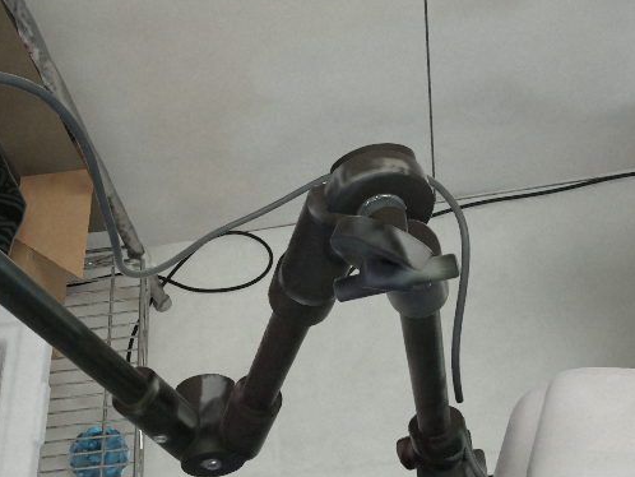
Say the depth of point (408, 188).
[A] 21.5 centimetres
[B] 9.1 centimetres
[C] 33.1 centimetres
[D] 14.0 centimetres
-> C
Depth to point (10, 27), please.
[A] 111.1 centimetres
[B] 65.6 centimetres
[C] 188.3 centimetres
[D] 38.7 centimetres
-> A
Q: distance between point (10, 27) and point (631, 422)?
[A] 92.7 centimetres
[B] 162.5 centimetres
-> A
